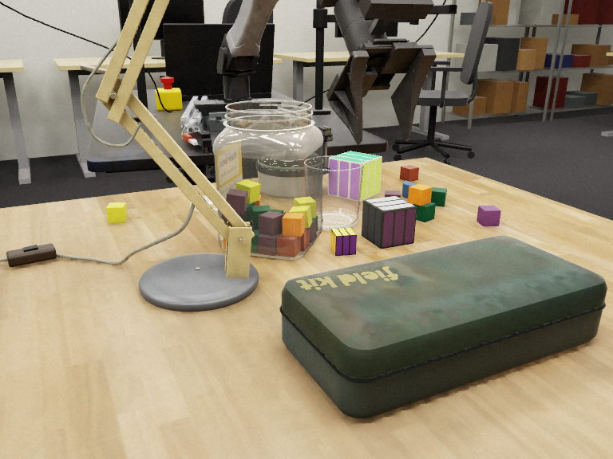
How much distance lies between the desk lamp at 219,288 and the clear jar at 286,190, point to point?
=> around 15.2 centimetres
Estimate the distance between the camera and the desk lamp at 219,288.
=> around 62.2 centimetres
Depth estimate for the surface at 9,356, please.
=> around 51.7 centimetres
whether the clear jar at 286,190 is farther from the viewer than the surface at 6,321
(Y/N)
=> Y
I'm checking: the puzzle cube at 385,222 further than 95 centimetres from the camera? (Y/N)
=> N
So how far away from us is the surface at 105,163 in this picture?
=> around 106.8 centimetres
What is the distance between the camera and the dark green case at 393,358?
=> around 42.6 centimetres
